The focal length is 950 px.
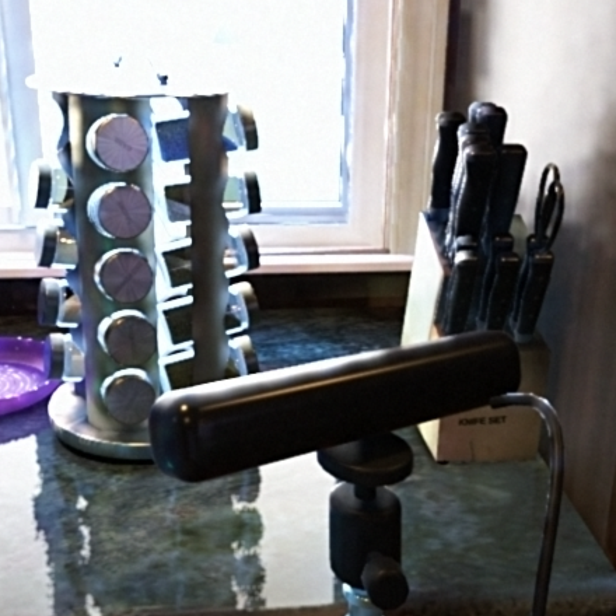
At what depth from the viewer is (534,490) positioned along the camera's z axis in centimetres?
83.3

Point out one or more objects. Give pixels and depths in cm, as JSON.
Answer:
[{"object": "wooden knife block", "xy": [455, 290], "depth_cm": 79.1}]

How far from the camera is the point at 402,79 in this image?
3.903 ft

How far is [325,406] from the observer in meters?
0.35

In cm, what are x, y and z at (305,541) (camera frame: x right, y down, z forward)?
(-0.1, 18.7, 75.9)

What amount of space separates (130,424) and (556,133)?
1.537 feet

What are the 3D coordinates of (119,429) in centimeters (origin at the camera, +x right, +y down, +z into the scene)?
(-17.2, 11.1, 88.0)

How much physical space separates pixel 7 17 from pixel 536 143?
2.147 ft

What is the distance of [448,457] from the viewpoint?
2.867ft

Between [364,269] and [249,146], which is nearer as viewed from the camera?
[249,146]

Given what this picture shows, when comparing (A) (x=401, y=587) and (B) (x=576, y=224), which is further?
(B) (x=576, y=224)

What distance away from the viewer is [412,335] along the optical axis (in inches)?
36.95

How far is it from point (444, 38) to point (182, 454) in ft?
3.13

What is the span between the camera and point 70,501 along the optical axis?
81.7cm

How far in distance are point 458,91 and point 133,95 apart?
0.55m

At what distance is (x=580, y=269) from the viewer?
0.80 m

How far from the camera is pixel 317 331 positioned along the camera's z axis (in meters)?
1.21

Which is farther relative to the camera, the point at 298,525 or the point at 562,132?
the point at 562,132
